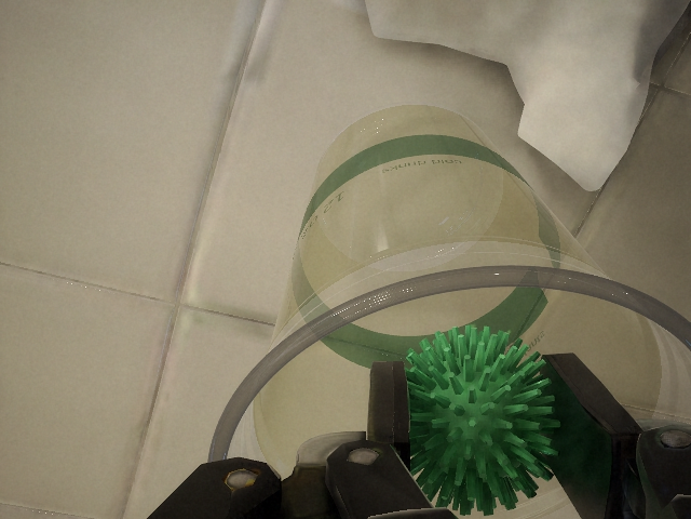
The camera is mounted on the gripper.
point-to-point distance the green spiky ball at (x=450, y=393)–pixel (x=248, y=114): 0.103 m
pixel (x=151, y=210) range from camera: 0.238 m
distance from camera to the green spiky ball at (x=450, y=393): 0.158 m
camera-to-pixel (x=154, y=431) distance: 0.290 m
